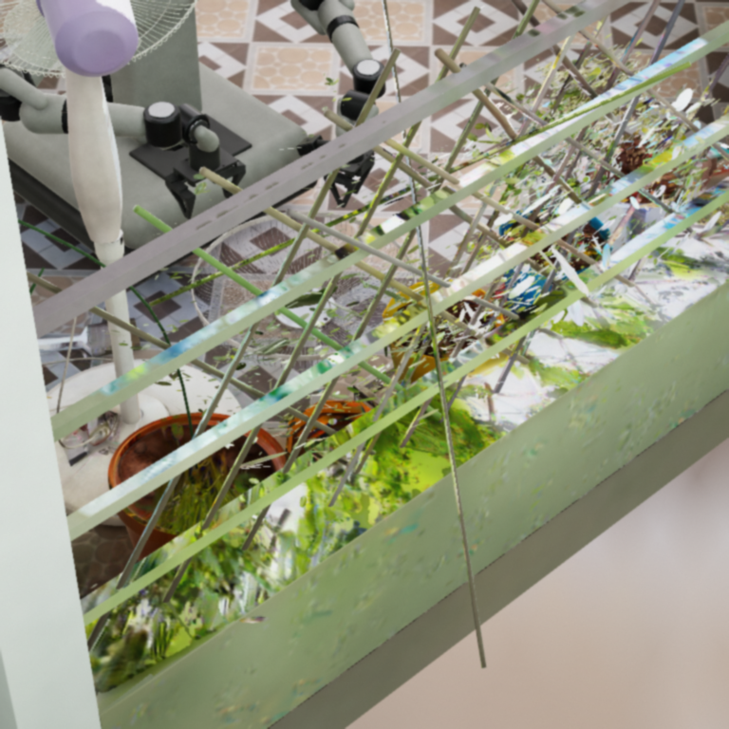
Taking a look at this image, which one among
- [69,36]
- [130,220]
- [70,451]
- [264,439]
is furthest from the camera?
[130,220]

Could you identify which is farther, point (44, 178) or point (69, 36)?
point (44, 178)

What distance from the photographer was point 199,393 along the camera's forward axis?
341.9 centimetres

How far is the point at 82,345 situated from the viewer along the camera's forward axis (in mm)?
3566

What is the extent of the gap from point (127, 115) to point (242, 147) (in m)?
0.544

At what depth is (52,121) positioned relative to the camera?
10.487 ft

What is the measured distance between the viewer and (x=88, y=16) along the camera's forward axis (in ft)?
8.803

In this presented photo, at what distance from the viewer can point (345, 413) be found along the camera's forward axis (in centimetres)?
319.4

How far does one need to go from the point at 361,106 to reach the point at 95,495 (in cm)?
93.3

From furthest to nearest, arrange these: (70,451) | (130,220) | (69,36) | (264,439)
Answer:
1. (130,220)
2. (70,451)
3. (264,439)
4. (69,36)

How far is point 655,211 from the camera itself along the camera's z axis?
3.404m

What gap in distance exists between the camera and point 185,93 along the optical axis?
3687 mm

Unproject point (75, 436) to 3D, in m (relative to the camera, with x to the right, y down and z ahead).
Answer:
(-0.519, 0.129, 3.326)

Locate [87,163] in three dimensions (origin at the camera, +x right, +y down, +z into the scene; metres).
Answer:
(-0.434, -0.315, 2.906)

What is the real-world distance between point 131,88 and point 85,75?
0.846 meters

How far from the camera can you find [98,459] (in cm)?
328.2

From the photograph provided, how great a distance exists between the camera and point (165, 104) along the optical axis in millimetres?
3191

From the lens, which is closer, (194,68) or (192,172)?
(192,172)

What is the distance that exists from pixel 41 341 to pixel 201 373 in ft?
1.088

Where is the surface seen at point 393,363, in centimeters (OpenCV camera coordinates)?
(4.9, -0.2, 315.7)

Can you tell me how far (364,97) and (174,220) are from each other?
1.449 feet

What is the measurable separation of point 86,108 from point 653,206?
3.652 ft

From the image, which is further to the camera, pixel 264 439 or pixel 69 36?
pixel 264 439
